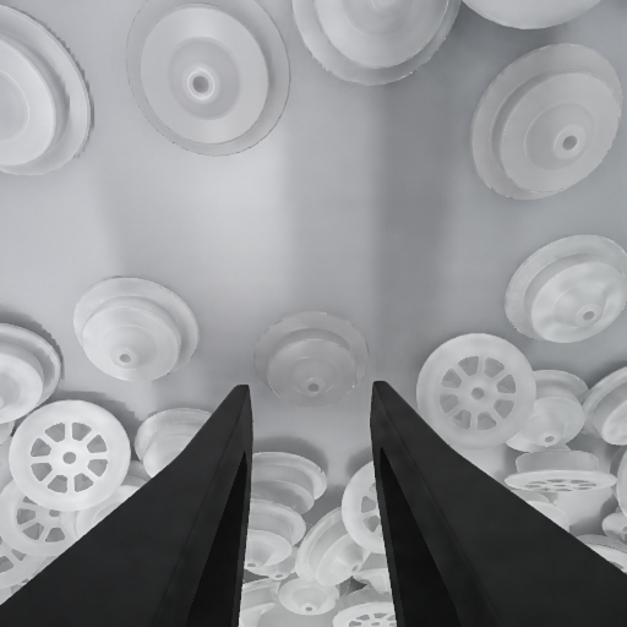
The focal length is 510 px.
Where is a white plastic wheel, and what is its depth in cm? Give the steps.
Pixel: (300, 356)
Edge pixels: (276, 394), (345, 319)
Span in pixels = sqrt((345 - 276)^2 + (394 - 319)^2) = 102 px
Physical span: about 2.5 cm
Distance from the camera = focal length * physical span / span in pixels = 510 * 2.5 / 102 = 12.5 cm
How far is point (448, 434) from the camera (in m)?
0.121
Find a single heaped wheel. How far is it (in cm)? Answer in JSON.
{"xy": [549, 475], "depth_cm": 13.2}
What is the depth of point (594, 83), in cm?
8.6
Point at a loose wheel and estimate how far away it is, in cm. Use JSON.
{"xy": [578, 281], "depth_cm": 10.8}
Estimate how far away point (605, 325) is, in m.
0.115
